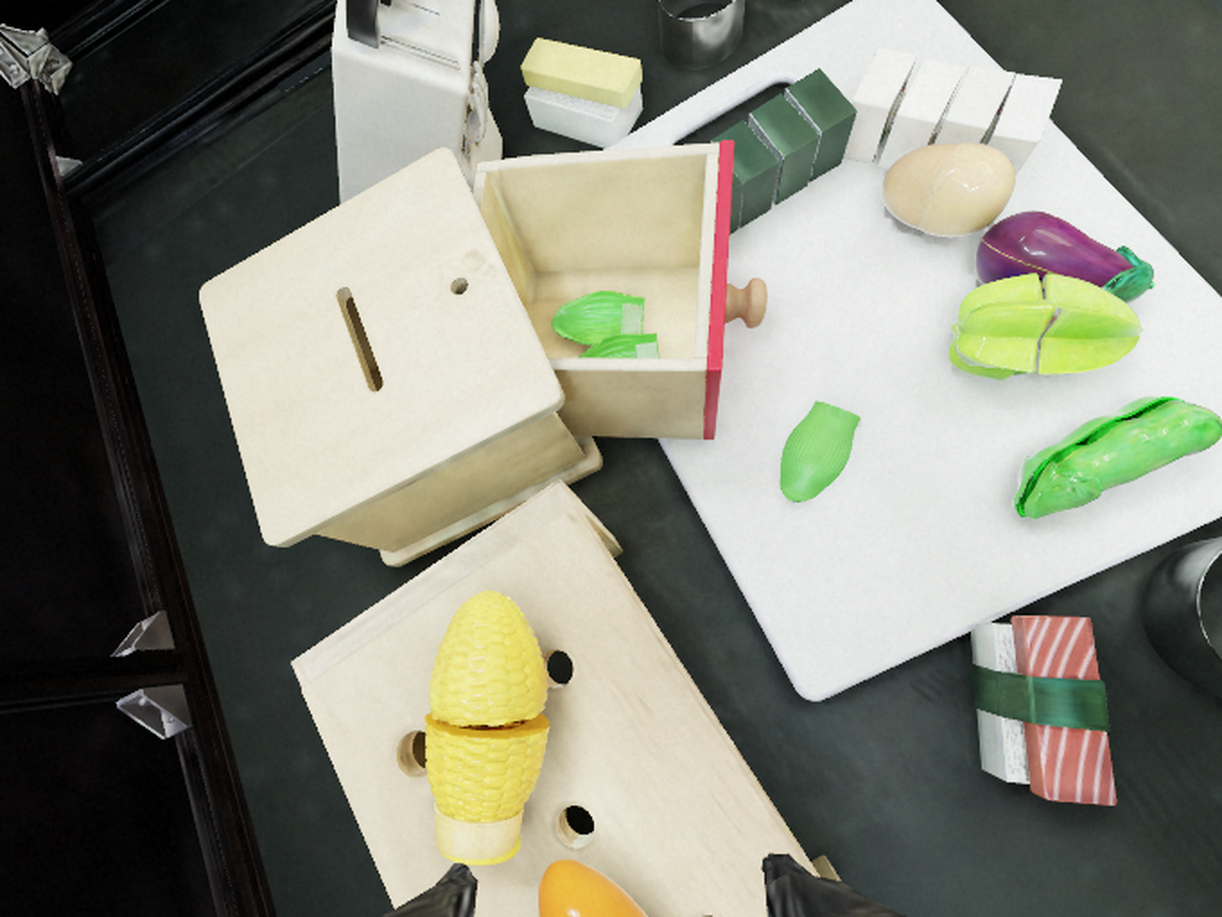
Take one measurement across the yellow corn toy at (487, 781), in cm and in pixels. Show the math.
Real span: about 4.0 cm
Edge pixels: (487, 724), (487, 864)
Apparent span = 864 - 724 = 140 px
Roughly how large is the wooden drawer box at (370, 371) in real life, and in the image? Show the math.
Real span: about 18.2 cm
Edge pixels: (300, 227), (453, 539)
Apparent span = sqrt((453 - 300)^2 + (539 - 227)^2) = 347 px
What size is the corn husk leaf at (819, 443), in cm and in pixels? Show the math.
Real span: about 5.6 cm
Edge pixels: (792, 500), (838, 407)
Apparent span = sqrt((838 - 792)^2 + (500 - 407)^2) = 104 px
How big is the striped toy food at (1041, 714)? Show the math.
Real span: about 7.5 cm
Edge pixels: (1033, 615), (1049, 800)
Apparent span = sqrt((1049 - 1033)^2 + (800 - 615)^2) = 186 px
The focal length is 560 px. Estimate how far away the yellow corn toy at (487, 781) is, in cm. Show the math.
Distance = focal length * real span / apparent span = 560 * 4.0 / 140 = 16.0 cm
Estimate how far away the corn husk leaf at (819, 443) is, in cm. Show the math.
Distance = focal length * real span / apparent span = 560 * 5.6 / 104 = 30.2 cm
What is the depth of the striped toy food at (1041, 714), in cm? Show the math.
Distance = focal length * real span / apparent span = 560 * 7.5 / 186 = 22.6 cm
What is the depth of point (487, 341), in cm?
24.7
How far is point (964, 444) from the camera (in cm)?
29.2
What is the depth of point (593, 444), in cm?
33.5
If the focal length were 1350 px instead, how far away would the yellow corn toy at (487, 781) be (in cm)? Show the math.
Distance = focal length * real span / apparent span = 1350 * 4.0 / 140 = 38.6 cm
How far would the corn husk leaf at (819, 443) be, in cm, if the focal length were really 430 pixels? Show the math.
Distance = focal length * real span / apparent span = 430 * 5.6 / 104 = 23.2 cm
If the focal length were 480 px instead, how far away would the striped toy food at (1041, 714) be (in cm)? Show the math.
Distance = focal length * real span / apparent span = 480 * 7.5 / 186 = 19.4 cm
